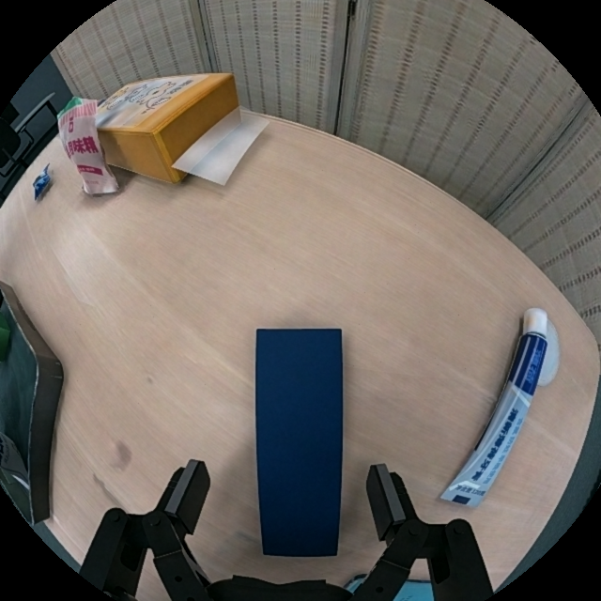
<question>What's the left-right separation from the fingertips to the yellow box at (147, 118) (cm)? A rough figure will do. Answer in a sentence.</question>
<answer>The left/right displacement of the yellow box at (147, 118) relative to the tool tip is 14 centimeters to the left.</answer>
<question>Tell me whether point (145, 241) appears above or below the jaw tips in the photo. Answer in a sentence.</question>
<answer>Point (145, 241) appears above the jaw tips in the photo.</answer>
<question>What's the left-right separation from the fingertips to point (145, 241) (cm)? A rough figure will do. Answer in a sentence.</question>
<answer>The left/right displacement of point (145, 241) relative to the tool tip is 15 centimeters to the left.</answer>
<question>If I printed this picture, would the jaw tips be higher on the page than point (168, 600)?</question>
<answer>Yes.</answer>
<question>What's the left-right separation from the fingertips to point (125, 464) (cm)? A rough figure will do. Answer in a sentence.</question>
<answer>The left/right displacement of point (125, 464) relative to the tool tip is 15 centimeters to the left.</answer>
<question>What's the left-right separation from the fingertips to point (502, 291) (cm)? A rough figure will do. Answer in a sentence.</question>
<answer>The left/right displacement of point (502, 291) relative to the tool tip is 21 centimeters to the right.</answer>
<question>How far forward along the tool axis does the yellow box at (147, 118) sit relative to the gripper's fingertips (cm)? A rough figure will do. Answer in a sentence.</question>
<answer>Ignoring sideways offset, the yellow box at (147, 118) is ahead of the fingertips along the gripper's axis by 10 centimeters.</answer>
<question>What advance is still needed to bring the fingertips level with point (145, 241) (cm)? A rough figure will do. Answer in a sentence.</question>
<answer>Measured along the approach axis, the fingertips are short of point (145, 241) by 12 centimeters.</answer>
